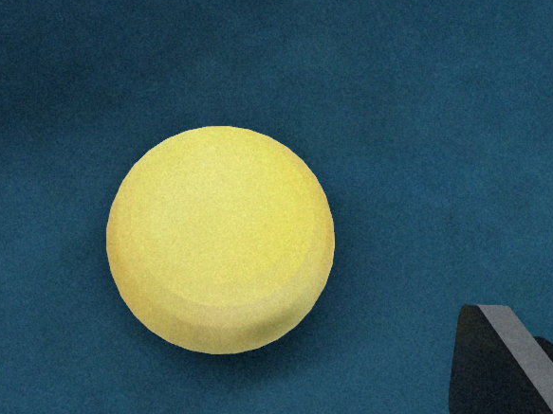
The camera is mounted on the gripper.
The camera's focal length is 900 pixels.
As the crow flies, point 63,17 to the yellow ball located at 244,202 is 9.8 centimetres.
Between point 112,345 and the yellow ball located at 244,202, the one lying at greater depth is point 112,345.
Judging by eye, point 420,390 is 22.3 centimetres from the camera.
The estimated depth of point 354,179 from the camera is 23.9 centimetres.
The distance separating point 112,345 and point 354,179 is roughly 7.6 centimetres.
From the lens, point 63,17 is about 24.6 centimetres away.
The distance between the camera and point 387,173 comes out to 24.0 centimetres.
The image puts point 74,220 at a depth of 22.8 centimetres.
